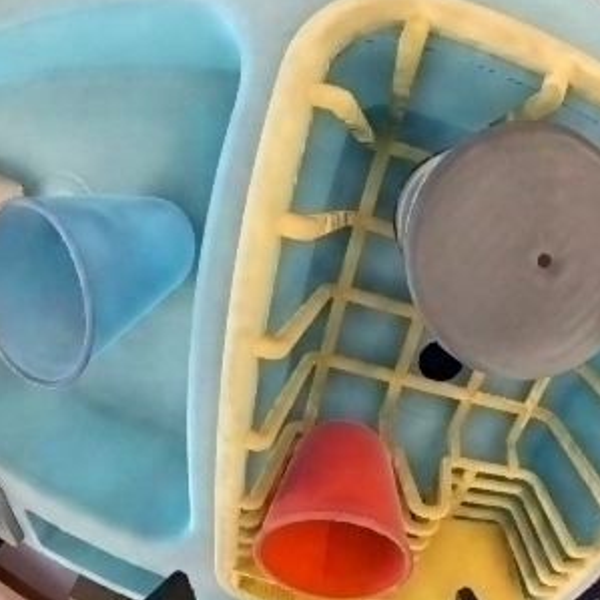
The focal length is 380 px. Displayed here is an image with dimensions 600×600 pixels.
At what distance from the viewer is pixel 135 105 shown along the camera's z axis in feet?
0.425

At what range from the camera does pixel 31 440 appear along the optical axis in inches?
5.60

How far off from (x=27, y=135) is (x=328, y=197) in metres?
0.152

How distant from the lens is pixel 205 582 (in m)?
0.119

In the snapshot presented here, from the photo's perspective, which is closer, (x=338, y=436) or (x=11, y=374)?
(x=338, y=436)

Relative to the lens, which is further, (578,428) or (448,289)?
(578,428)

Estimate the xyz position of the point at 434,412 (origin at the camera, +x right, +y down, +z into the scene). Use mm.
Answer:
(52, 44, 138)

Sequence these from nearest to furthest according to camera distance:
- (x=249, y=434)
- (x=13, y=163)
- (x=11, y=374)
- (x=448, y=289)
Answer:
1. (x=448, y=289)
2. (x=249, y=434)
3. (x=13, y=163)
4. (x=11, y=374)

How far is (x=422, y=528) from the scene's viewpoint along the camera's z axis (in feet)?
0.327

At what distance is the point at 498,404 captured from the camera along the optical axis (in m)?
0.122

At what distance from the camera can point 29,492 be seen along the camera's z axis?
0.415 ft

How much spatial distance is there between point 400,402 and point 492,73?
11.7 cm

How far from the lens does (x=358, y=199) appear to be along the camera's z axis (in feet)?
0.395

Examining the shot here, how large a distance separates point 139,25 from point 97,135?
67 millimetres

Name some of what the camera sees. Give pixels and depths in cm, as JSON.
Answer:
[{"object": "light blue cup", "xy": [35, 300], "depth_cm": 10.4}, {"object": "yellow dish rack", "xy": [432, 578], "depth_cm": 10.5}, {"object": "red cup", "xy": [356, 542], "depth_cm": 10.5}]

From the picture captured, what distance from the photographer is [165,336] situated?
155 millimetres

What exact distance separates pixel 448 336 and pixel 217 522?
84 mm

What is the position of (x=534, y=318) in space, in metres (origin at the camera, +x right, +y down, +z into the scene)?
(0.039, 0.002, 0.055)
